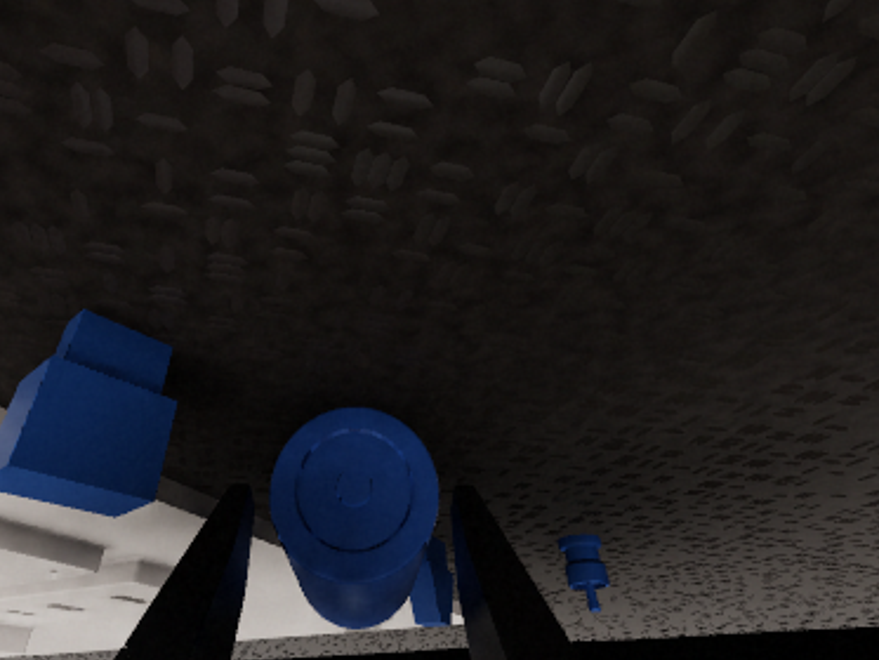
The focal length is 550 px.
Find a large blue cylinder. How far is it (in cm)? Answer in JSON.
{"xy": [354, 559], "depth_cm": 9.8}
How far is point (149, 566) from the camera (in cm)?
19.4
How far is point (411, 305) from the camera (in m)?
0.089
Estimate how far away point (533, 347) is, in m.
0.099
